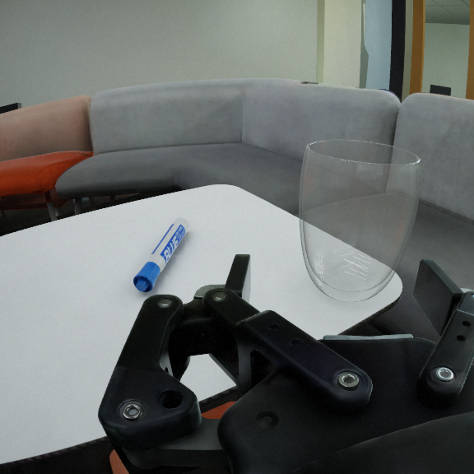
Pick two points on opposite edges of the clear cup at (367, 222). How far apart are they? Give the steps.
Real size ≈ 8.0 cm
Edges: (298, 215), (413, 227)
Apparent size = √((413 − 298)² + (227 − 215)²) = 116 px
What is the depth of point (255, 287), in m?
0.267
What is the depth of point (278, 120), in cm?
166.7
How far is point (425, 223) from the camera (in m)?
0.837
